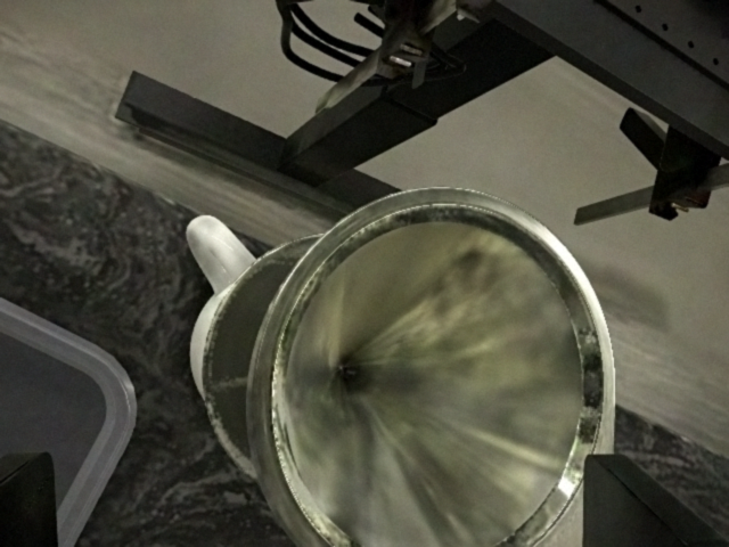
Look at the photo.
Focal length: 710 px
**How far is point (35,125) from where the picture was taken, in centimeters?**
110.9 cm

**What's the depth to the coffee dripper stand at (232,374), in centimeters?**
24.7 cm

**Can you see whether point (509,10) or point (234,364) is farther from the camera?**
point (509,10)

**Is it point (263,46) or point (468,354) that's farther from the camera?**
point (263,46)

